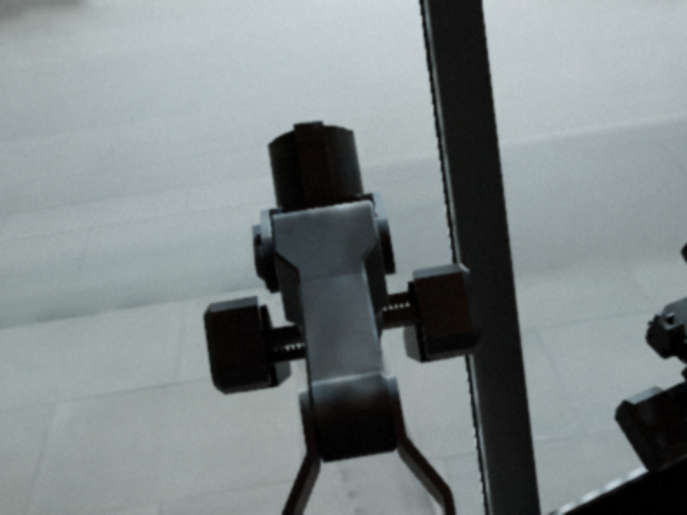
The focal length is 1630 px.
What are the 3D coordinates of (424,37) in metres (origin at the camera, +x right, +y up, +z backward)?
(0.078, 0.212, -1.569)

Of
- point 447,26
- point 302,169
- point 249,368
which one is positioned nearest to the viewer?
point 302,169

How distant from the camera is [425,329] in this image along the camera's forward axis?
1109 mm

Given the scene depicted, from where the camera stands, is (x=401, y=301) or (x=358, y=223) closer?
(x=358, y=223)

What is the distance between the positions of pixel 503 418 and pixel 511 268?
0.538 ft

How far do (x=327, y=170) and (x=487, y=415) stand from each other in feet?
2.270

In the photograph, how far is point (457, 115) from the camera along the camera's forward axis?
1544 mm

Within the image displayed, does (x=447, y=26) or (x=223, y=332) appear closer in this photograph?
(x=223, y=332)

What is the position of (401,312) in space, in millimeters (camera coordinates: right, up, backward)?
(40, -38, -1120)

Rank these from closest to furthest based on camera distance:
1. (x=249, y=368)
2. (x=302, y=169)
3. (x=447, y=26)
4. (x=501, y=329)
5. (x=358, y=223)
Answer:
(x=358, y=223) < (x=302, y=169) < (x=249, y=368) < (x=447, y=26) < (x=501, y=329)

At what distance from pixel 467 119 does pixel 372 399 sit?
2.602ft

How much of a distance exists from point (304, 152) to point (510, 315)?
639 mm

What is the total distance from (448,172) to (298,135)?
0.566 m

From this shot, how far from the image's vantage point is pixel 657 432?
1299mm

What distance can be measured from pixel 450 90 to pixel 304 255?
0.643 metres

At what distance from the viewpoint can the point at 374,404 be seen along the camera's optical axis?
78.5cm

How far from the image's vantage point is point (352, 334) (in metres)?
0.842

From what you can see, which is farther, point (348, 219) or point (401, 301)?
point (401, 301)

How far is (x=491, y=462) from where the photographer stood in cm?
167.6

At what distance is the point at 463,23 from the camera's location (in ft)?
4.964

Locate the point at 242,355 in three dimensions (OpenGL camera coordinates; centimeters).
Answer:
(-6.9, -6.7, -111.0)

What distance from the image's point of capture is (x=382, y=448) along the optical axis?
0.792 metres

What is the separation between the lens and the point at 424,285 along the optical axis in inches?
44.05
